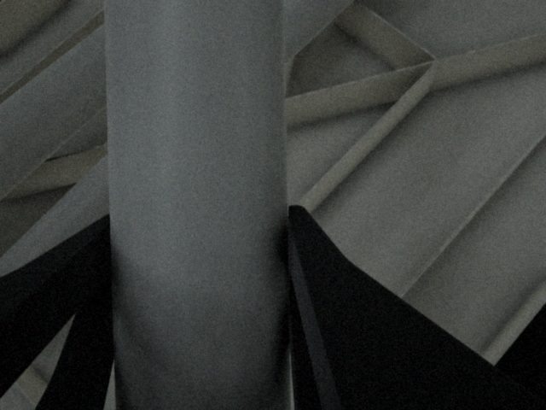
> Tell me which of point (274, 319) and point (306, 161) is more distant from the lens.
point (306, 161)
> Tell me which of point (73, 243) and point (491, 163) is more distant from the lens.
point (491, 163)
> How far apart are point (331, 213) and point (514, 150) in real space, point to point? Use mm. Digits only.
125
